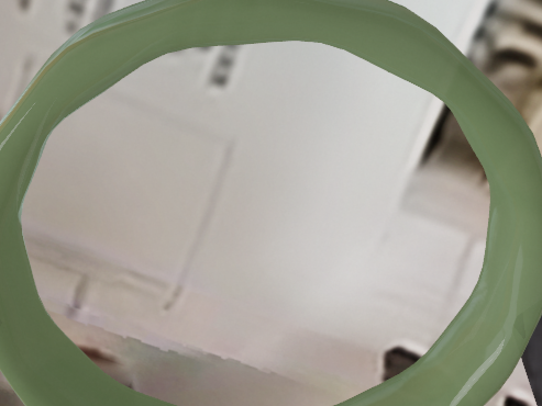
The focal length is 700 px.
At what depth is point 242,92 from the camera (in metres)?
0.104

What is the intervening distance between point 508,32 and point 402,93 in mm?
17

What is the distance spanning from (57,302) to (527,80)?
0.081 metres

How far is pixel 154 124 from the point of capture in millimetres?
105

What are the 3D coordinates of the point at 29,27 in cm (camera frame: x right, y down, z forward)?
(-3.5, -2.6, 10.1)

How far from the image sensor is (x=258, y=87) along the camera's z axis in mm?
103

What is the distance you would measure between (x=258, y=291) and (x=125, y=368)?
0.026 meters

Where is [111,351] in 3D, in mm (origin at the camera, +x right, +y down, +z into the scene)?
(-27, 25, 116)

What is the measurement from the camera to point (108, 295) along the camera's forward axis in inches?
4.44

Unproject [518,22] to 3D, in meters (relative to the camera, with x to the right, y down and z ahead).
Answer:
(0.035, -0.026, 0.101)

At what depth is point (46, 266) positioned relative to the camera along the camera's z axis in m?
0.111

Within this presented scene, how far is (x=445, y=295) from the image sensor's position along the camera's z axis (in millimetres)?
113

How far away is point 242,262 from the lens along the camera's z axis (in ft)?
0.365

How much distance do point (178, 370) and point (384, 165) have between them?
1.89 inches

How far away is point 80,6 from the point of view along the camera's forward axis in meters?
0.100

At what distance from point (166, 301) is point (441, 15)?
0.061 meters

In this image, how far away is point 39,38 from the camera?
0.331ft

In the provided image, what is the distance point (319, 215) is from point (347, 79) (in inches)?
0.84
